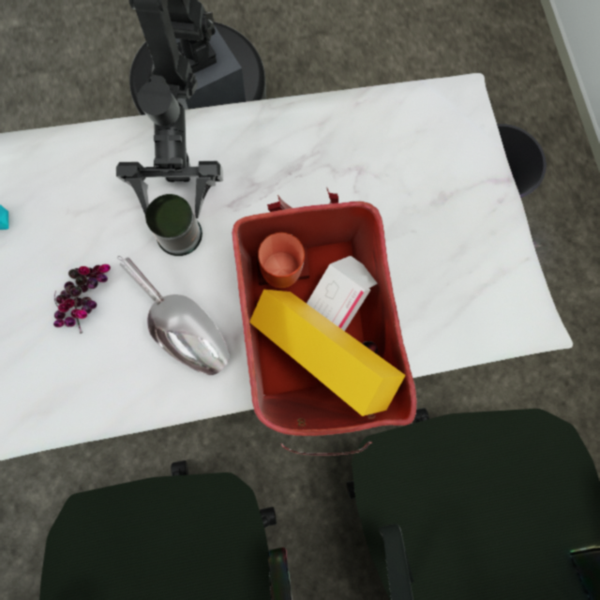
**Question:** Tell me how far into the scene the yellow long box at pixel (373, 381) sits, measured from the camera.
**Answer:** 75.1 centimeters.

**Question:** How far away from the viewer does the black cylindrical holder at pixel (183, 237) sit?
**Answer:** 93.0 centimeters.

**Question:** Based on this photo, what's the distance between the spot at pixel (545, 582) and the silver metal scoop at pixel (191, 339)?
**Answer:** 97.0 centimeters.

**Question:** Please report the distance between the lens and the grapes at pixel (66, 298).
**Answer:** 94.4 centimeters.

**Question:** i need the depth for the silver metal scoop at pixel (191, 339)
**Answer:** 96.2 centimeters.

